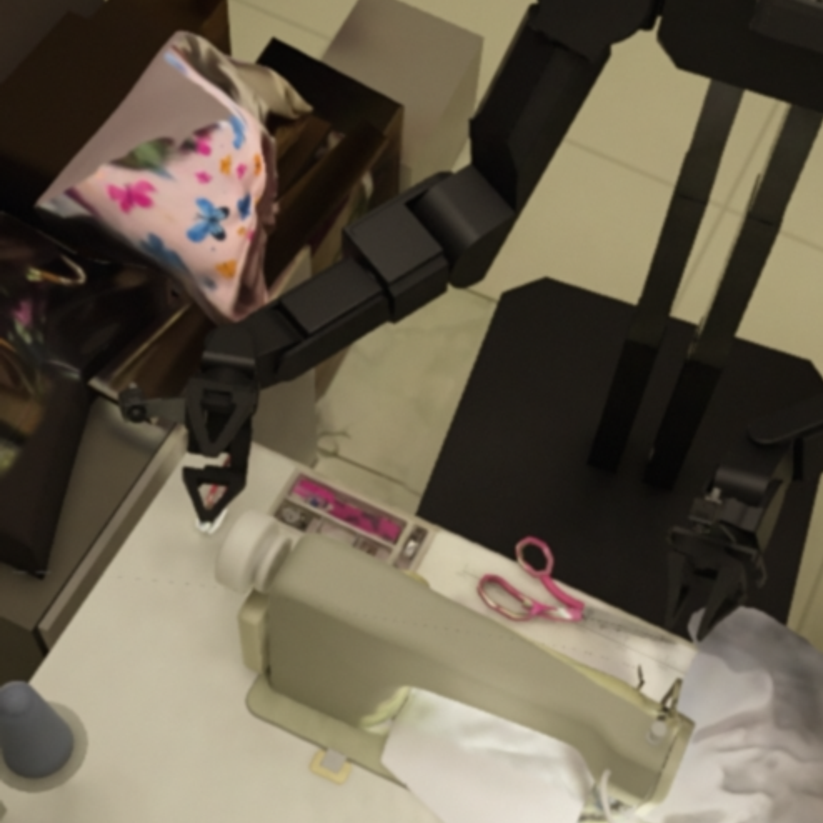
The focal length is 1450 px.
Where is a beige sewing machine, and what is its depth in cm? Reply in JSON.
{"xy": [317, 670], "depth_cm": 149.0}
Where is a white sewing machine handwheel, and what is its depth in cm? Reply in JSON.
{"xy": [244, 555], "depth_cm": 140.3}
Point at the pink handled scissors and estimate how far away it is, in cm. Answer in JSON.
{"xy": [602, 617], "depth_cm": 164.8}
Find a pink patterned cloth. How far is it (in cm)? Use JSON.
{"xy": [207, 167], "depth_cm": 183.5}
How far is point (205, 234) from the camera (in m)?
1.849
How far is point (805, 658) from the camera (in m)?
1.675
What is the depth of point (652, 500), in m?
2.341
